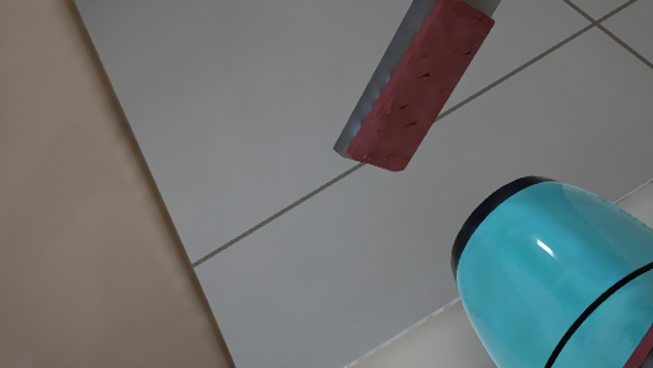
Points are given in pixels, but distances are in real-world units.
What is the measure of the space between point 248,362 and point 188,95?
0.389m

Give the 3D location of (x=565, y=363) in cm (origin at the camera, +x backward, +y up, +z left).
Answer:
(-62.1, -6.7, -8.9)

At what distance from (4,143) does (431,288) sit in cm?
97.2

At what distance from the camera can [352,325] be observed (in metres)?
1.687

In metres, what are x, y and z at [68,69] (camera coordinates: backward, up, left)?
(-0.765, 0.052, 0.118)

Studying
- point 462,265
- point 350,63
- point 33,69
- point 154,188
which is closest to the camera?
point 462,265

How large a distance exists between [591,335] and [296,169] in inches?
48.31

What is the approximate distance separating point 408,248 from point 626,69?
35.1cm

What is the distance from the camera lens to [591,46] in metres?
1.918

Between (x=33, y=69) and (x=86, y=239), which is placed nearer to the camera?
(x=33, y=69)

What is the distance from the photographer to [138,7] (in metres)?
2.036

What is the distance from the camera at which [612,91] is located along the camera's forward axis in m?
1.868

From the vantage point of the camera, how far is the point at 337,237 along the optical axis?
1765 mm

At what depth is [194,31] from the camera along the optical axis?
6.553 feet

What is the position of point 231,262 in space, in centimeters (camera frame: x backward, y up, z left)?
(-175.6, -8.2, 10.0)

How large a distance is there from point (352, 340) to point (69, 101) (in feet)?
3.058

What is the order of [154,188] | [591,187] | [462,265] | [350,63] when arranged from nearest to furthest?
[462,265] < [154,188] < [591,187] < [350,63]

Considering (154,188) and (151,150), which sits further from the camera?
(151,150)

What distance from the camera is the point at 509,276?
649 millimetres

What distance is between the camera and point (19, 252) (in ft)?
2.666

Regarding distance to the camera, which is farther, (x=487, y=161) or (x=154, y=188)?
(x=487, y=161)

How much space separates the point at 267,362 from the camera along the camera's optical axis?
1666mm

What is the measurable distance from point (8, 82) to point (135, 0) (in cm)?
129.5
